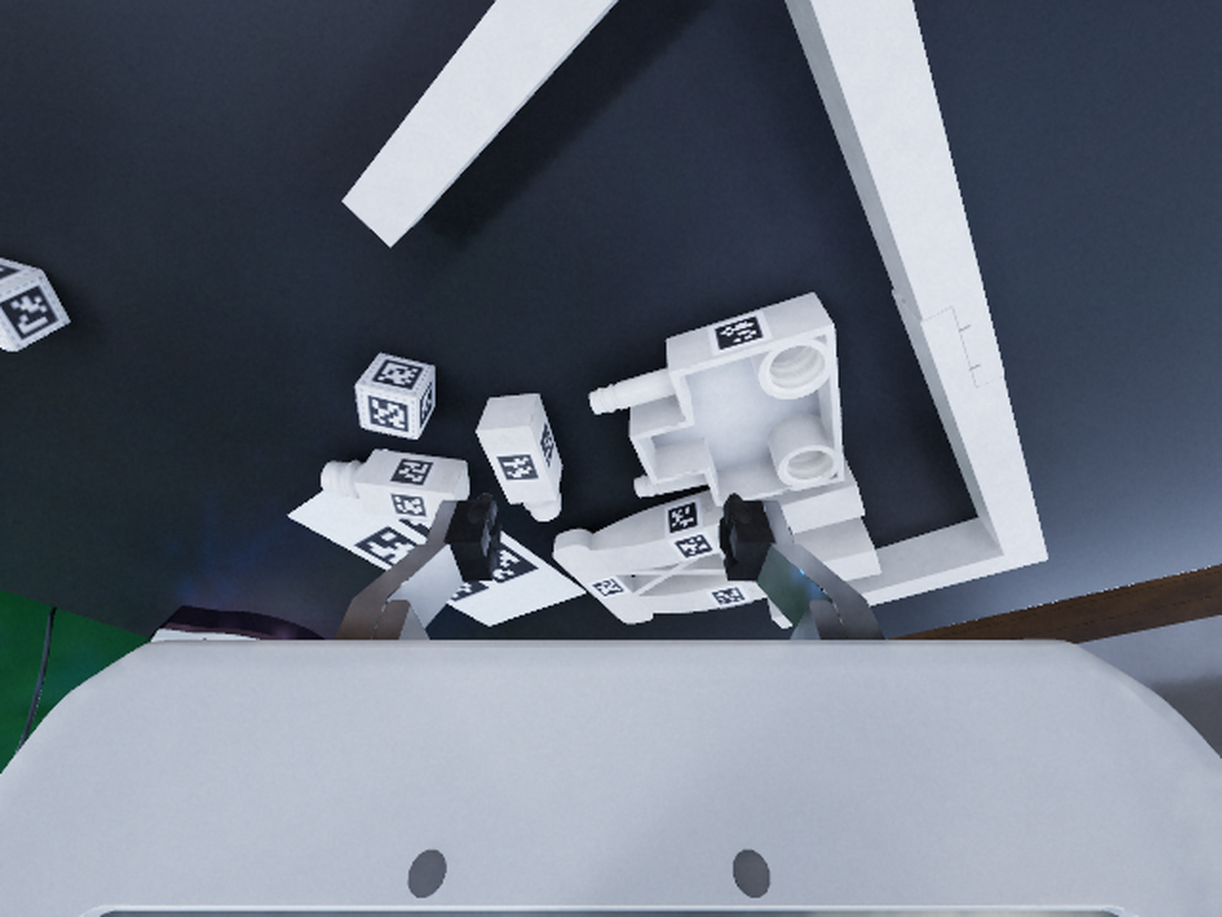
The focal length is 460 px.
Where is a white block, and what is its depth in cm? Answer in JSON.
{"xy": [524, 467], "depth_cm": 25.9}
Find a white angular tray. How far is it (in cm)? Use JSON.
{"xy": [772, 421], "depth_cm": 25.9}
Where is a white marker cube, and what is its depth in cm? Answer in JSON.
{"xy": [407, 398], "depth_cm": 22.9}
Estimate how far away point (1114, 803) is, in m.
0.070
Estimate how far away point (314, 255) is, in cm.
21.2
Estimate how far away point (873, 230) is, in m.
0.189
